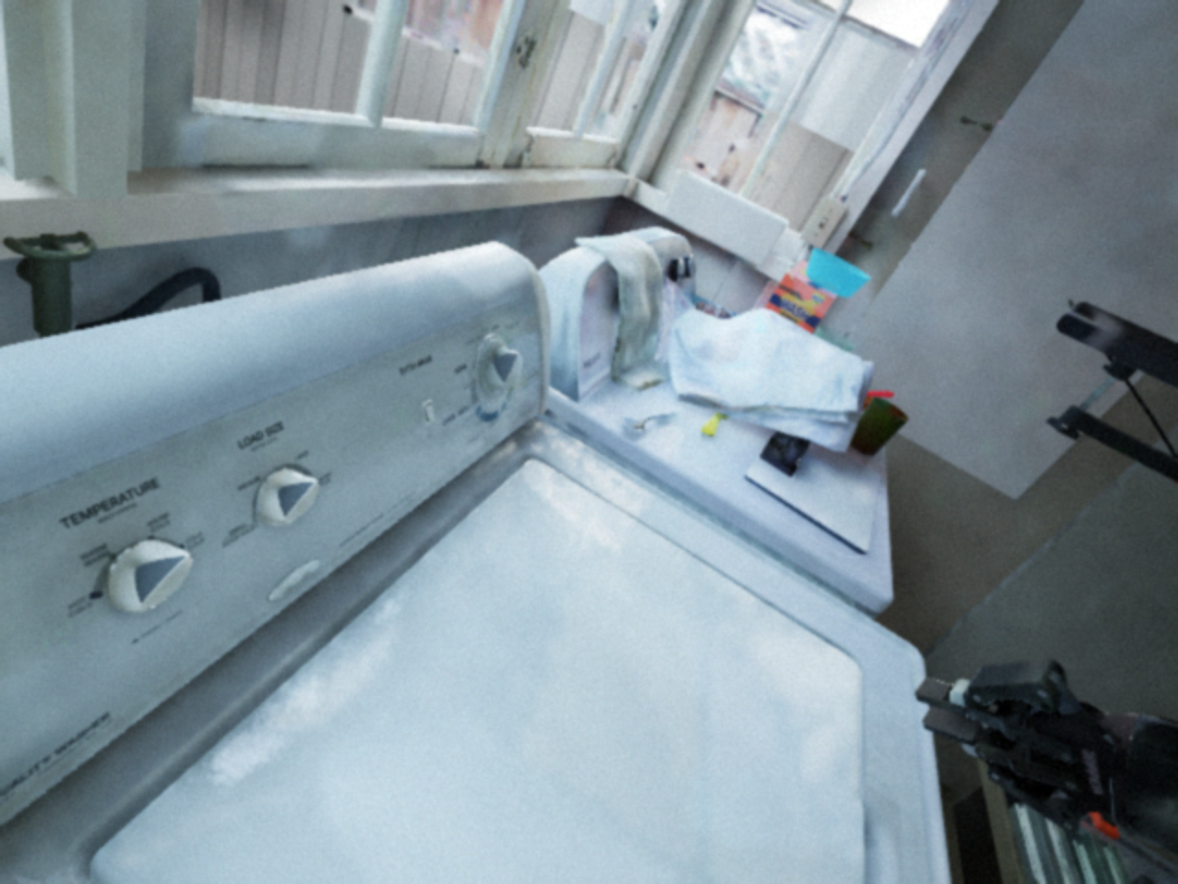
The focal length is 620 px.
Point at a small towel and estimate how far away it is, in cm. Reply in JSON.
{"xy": [637, 301], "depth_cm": 100.0}
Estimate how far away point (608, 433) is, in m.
0.87
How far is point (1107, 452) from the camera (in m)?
1.42
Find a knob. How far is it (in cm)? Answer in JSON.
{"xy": [133, 568], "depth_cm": 32.9}
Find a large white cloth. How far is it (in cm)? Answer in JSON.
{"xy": [742, 371], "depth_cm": 105.2}
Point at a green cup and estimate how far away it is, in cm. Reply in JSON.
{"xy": [888, 417], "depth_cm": 113.3}
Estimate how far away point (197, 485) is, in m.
0.36
